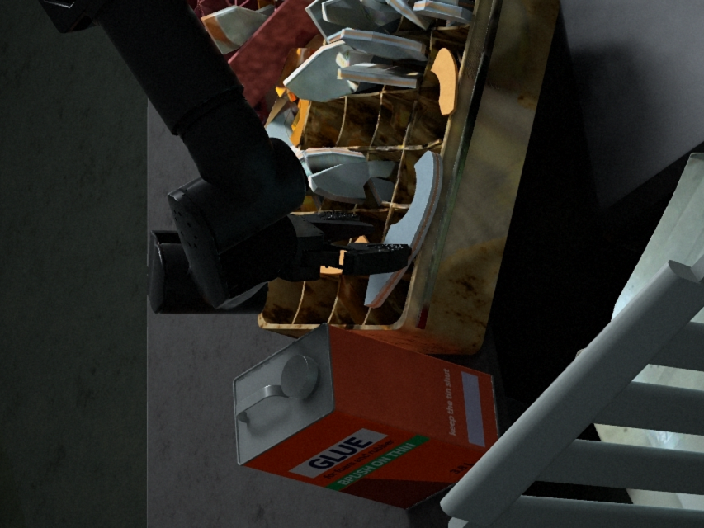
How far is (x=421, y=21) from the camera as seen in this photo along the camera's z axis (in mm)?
3276

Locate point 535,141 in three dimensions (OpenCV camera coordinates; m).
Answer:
(0.252, -0.169, 3.825)

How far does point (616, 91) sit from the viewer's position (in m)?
3.312

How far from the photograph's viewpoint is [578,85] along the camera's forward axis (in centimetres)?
336.9

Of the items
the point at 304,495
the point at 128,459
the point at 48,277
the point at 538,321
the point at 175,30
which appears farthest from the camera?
the point at 48,277

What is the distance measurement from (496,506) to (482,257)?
2.694ft

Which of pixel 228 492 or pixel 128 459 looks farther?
pixel 128 459

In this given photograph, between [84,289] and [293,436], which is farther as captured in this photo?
[84,289]

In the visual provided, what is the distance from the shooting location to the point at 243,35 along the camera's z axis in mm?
3576

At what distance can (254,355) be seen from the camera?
11.810 ft

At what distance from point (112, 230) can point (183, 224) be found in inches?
75.52

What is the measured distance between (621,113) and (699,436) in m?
0.608

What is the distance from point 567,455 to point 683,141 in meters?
0.838

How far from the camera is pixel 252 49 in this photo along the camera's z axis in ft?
11.765

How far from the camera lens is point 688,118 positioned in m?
3.201

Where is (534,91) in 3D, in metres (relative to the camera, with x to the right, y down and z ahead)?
(0.215, -0.203, 3.277)

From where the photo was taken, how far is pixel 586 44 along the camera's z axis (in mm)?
3378
